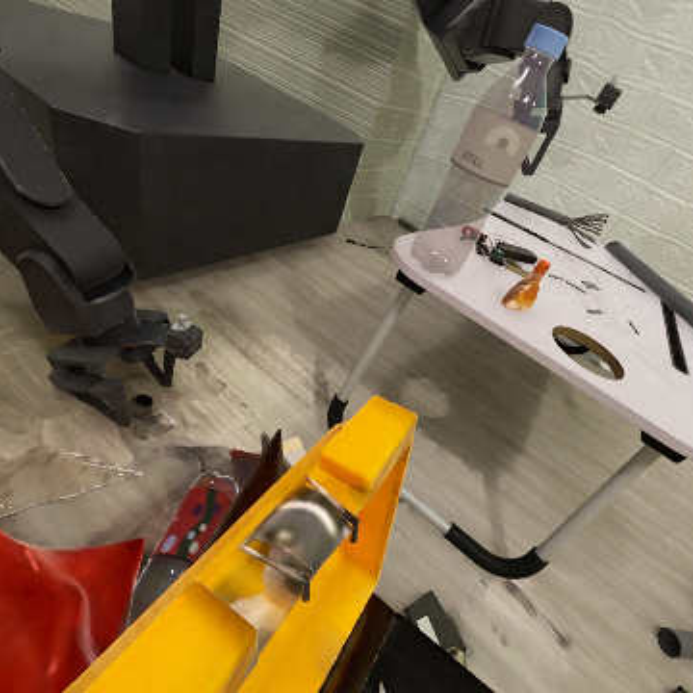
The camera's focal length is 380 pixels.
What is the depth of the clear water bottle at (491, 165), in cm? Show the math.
Actual span: about 5.8 cm
Endpoints: (456, 148), (513, 176)
Apparent span = sqrt((513 - 456)^2 + (176 - 148)^2) = 64 px
Depth = focal length * actual span / apparent span = 380 * 5.8 / 64 = 34.4 cm
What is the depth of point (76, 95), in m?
0.462
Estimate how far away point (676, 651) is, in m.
0.468
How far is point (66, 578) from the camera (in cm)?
26.9
